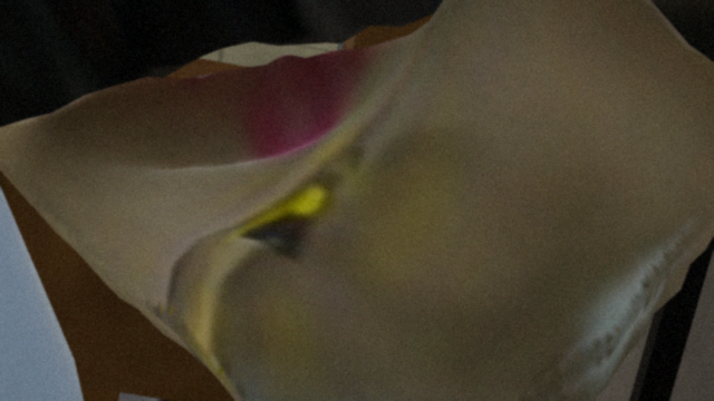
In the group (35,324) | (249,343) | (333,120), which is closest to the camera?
(35,324)

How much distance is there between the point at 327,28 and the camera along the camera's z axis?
46.1 cm

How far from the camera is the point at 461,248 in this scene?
0.396m

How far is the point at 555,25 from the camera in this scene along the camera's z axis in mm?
373

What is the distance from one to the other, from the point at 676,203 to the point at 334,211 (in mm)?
67

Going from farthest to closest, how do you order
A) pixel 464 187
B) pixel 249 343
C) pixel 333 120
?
pixel 333 120 → pixel 464 187 → pixel 249 343

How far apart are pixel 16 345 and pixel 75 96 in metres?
0.378

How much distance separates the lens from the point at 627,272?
0.384 meters

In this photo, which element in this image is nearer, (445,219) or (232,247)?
(232,247)

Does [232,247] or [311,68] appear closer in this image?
[232,247]

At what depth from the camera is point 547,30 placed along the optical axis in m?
0.373

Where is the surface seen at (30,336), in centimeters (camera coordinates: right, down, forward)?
(-2.2, 0.9, 13.3)

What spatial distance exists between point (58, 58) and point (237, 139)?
0.061m

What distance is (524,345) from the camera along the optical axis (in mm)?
391

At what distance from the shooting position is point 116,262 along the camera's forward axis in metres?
0.400

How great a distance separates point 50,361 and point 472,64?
0.834 ft

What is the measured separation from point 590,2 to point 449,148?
42 millimetres

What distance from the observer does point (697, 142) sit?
1.301ft

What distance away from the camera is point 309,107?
43.5 centimetres

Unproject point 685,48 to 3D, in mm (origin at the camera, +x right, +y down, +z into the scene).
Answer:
(65, -30, 396)

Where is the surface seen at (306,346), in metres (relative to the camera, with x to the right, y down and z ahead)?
(-0.009, 0.027, 0.368)

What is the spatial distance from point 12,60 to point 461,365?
145 millimetres

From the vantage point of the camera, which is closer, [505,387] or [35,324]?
[35,324]
